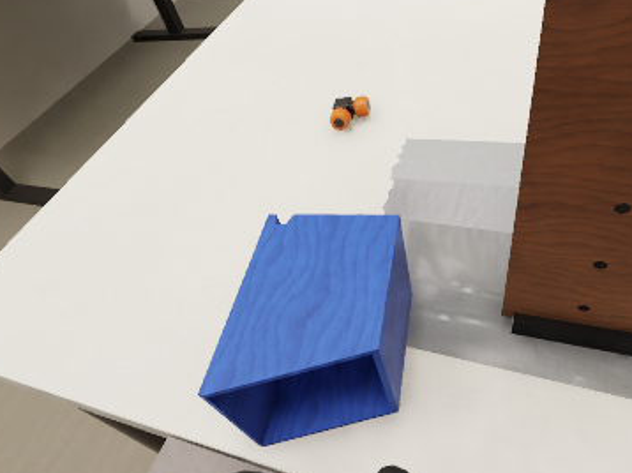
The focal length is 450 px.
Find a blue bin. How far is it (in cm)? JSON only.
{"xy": [308, 332], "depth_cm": 18.5}
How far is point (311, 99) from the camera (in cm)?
44.0
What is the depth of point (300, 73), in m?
0.48
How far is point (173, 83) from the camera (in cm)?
52.3
